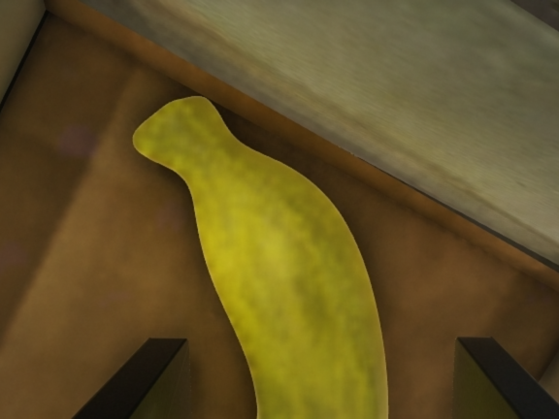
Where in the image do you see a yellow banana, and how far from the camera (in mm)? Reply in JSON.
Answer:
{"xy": [277, 241], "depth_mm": 72}

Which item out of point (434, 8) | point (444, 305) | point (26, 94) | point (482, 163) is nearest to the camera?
point (434, 8)

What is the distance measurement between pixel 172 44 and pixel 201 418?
0.084 metres

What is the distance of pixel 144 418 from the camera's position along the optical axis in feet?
0.211

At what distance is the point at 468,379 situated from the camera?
0.074 meters

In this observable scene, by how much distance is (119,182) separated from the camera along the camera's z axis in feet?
0.314

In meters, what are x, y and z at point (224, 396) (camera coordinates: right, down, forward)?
(-0.012, 0.042, 0.104)

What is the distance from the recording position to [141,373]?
7.1 cm

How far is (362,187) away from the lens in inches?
4.05

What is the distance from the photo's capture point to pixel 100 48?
0.092 metres

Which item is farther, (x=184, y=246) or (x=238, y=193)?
(x=184, y=246)

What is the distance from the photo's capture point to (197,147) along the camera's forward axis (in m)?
0.078

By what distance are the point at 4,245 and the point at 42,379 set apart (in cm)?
2.9

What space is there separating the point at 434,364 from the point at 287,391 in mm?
57

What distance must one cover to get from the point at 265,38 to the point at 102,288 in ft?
0.210

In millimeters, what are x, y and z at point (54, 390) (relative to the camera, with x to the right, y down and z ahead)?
(-47, 38, 99)

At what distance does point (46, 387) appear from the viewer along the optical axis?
0.099 metres

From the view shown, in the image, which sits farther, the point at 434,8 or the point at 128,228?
the point at 128,228
